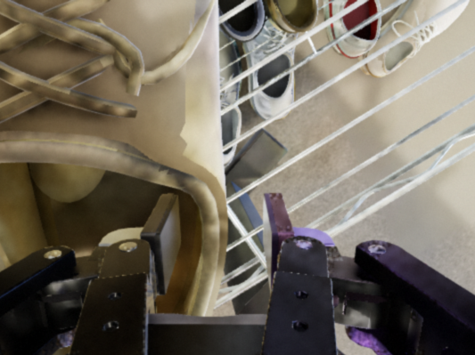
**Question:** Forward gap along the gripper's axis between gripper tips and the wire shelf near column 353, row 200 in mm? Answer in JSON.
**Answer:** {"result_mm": 110}

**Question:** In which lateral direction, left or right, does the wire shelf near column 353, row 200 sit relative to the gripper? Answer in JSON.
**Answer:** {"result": "right"}

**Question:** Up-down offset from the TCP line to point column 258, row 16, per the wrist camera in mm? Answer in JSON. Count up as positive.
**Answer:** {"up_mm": 104}

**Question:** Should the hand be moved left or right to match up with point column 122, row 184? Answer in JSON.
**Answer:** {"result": "left"}

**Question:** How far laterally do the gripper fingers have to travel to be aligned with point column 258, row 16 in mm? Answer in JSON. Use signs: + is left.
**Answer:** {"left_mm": -39}

